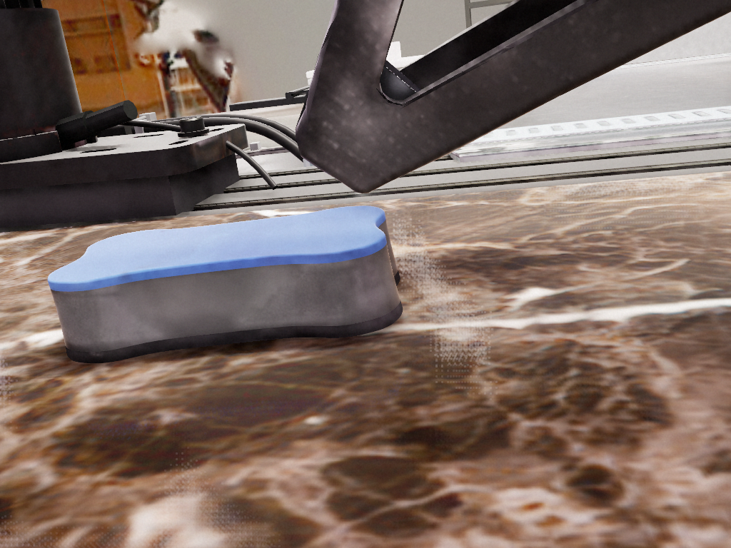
Estimate how far from the lens the blue eraser at (119, 292) is. Give it in centimetres.
13.6 cm

How far does the spot at (68, 119) lie from the point of view of this shot? Give it in centimetres.
29.3 cm

What's the range from the camera to the spot at (59, 362)? Give it in centimetres.
14.2 cm

Could you estimate how far the spot at (598, 526) is from the camera? Give it in centimetres.
7.7 cm

How far does the spot at (513, 142) lie from the point of view of this shot? Give it in centimetres.
31.8 cm

What's the range from the camera to the spot at (190, 133)? Give it in centimetres.
28.5 cm

Depth of the spot at (253, 500) from the viewer? Give it in centimetres.
8.9 cm

Quick sanity check: the spot at (171, 482) more than 4.6 cm out from the camera?
Yes

